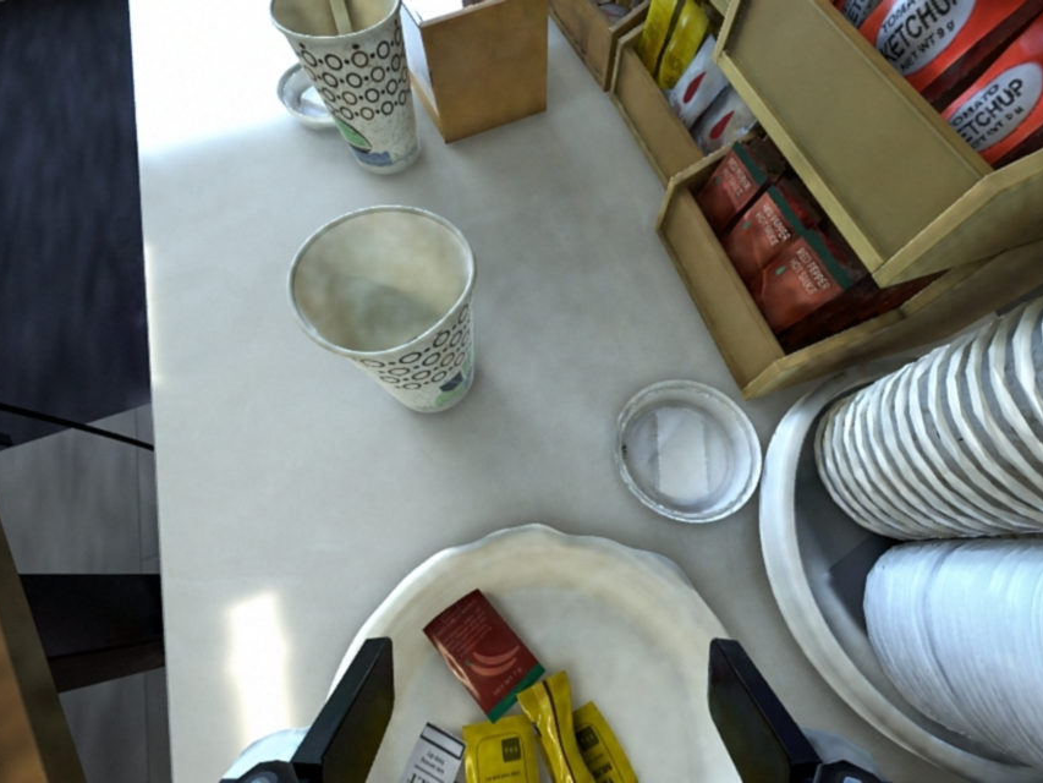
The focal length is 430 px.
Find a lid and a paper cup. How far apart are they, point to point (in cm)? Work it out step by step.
Lid: pixel (674, 469), depth ≈ 27.8 cm
Paper cup: pixel (396, 264), depth ≈ 25.3 cm
Offset across the image ≈ 21.1 cm
Depth offset = 27.8 - 25.3 = 2.5 cm
Distance = sqrt(offset across the image^2 + depth offset^2) = sqrt(21.1^2 + 2.5^2) = 21.2 cm
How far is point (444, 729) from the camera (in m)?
0.23
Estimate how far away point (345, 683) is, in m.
0.10
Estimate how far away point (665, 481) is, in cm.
27.5
